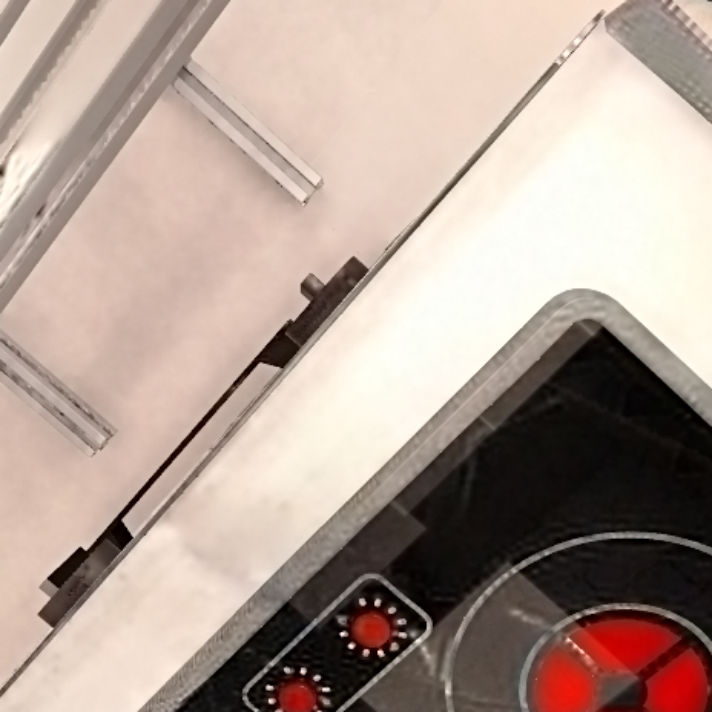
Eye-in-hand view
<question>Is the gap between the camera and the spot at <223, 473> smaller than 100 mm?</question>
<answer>no</answer>
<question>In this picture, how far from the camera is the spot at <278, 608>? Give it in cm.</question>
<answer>15.8 cm</answer>
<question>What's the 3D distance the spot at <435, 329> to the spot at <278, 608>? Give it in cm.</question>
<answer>10.2 cm</answer>
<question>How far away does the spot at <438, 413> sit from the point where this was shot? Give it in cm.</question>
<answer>15.2 cm</answer>
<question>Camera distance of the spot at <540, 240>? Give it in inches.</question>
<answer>5.8 in</answer>
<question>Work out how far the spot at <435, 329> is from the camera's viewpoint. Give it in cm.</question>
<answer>15.0 cm</answer>
